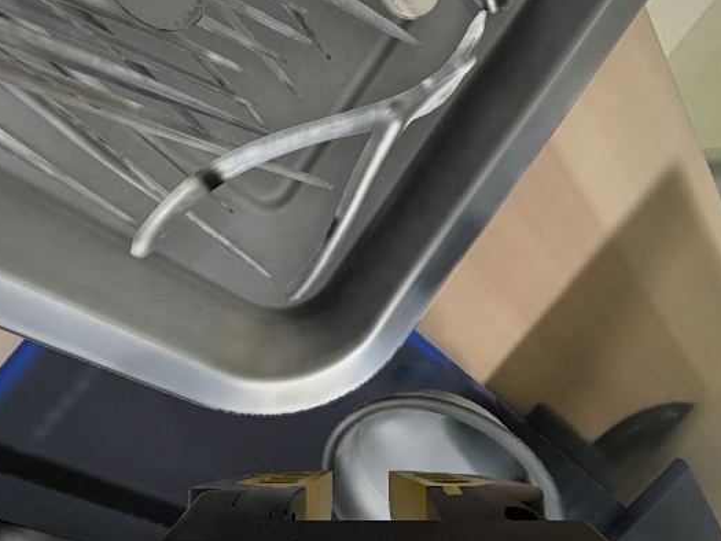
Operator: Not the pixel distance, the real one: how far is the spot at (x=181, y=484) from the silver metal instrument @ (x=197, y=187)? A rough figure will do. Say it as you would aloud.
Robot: four inches
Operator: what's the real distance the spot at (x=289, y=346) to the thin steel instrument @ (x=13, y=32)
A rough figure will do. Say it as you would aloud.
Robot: four inches
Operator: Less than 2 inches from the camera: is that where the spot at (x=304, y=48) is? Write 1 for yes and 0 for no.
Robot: 0
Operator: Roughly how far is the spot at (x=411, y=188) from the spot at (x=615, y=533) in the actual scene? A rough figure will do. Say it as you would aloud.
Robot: eleven inches
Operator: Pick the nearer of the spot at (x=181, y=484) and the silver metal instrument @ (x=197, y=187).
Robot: the silver metal instrument @ (x=197, y=187)
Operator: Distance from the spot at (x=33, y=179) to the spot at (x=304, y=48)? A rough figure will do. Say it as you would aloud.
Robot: three inches
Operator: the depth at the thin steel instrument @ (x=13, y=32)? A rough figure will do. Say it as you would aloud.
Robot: three inches
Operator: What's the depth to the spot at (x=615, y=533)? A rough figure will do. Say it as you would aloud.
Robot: nine inches
